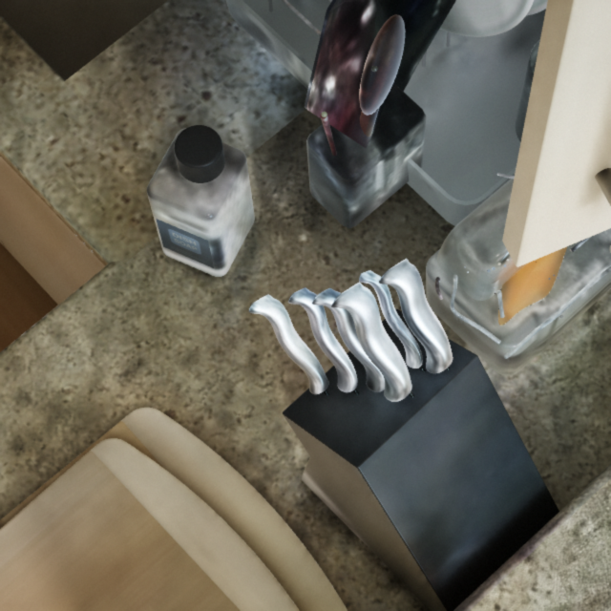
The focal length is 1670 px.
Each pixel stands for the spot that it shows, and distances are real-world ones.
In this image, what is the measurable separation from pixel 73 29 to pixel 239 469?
0.64 metres

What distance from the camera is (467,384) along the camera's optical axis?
130.4 cm

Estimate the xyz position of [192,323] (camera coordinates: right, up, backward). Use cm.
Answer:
(-10.5, -1.6, -155.1)

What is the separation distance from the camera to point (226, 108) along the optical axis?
1635 mm

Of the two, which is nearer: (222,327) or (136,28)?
(222,327)

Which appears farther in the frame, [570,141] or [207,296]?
[207,296]

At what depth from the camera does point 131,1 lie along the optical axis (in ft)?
6.23

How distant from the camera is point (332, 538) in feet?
4.82

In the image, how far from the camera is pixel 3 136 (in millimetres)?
1631

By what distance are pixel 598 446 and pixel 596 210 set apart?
62.6cm

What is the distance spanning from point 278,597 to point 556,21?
81.1 cm

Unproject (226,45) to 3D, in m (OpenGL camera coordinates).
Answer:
(-0.078, 0.259, -1.661)

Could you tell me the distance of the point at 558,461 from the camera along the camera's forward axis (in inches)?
58.64

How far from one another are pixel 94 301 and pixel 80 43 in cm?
43.5

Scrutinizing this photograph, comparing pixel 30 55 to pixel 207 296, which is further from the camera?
pixel 30 55

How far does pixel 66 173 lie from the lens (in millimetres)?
1613

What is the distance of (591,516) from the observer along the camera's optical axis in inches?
53.32
